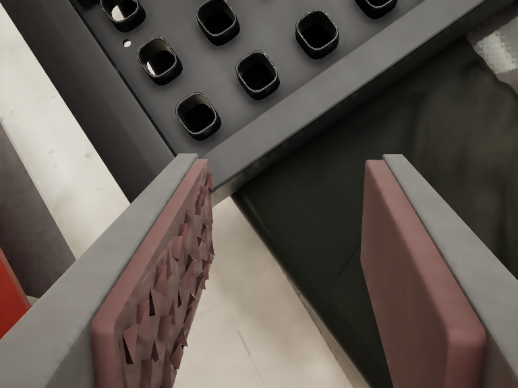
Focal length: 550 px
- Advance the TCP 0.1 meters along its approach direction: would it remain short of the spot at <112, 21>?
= Nope
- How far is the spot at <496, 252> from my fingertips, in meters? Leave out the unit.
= 0.079
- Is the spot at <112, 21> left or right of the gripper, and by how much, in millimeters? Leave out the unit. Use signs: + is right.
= -49
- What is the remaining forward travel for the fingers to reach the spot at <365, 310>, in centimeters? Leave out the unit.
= 4.1
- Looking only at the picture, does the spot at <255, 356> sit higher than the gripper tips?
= Nope
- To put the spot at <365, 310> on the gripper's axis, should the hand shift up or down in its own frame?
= down
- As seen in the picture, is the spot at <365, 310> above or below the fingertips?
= Below
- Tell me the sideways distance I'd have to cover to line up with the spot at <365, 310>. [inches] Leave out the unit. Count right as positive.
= +0.8
